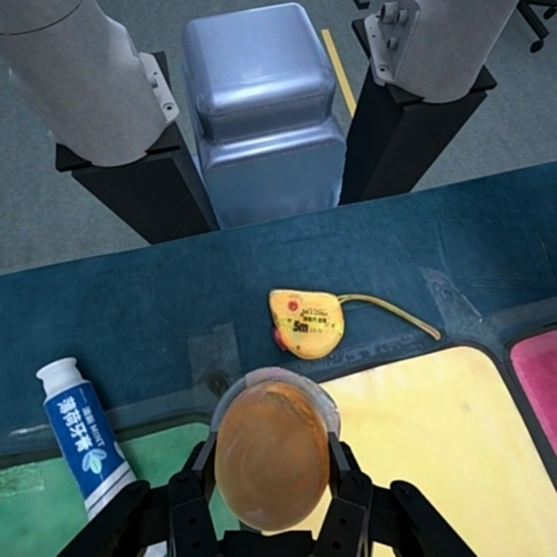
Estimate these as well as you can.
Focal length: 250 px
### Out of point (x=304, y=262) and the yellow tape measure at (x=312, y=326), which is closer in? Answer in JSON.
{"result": "yellow tape measure at (x=312, y=326)"}

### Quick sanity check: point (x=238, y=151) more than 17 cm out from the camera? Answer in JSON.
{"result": true}

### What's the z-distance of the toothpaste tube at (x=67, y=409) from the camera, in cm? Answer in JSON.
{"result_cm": 21.9}

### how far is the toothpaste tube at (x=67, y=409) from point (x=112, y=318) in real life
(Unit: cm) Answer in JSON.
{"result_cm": 9.5}

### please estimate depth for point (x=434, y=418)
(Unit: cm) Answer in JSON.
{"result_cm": 24.8}

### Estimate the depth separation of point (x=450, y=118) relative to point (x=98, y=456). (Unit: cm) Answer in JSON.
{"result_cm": 20.4}

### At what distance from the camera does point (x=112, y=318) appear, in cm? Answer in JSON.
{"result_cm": 28.2}

